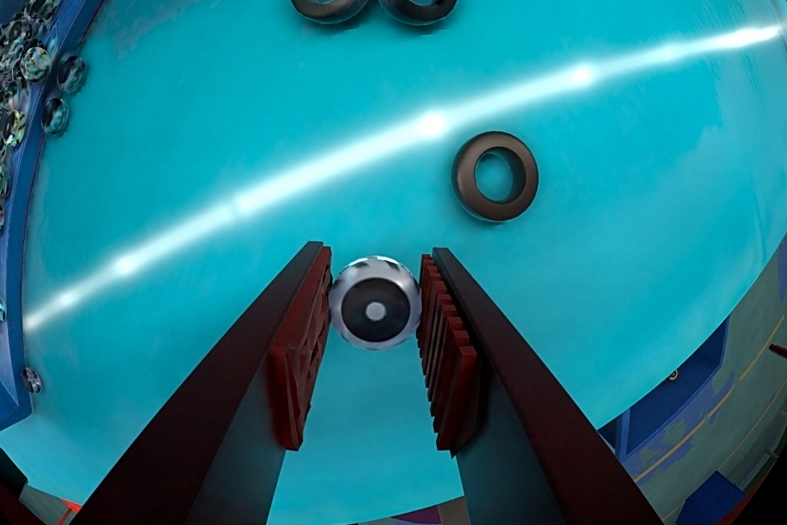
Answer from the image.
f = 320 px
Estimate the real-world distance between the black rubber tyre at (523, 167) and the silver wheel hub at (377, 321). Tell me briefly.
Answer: Best guess: 0.086 metres.
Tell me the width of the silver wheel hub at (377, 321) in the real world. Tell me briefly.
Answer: Something like 0.021 metres.
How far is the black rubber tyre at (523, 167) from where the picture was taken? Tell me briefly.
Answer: 0.116 metres from the camera.
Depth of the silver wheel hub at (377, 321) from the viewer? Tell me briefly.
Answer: The depth is 0.070 metres.
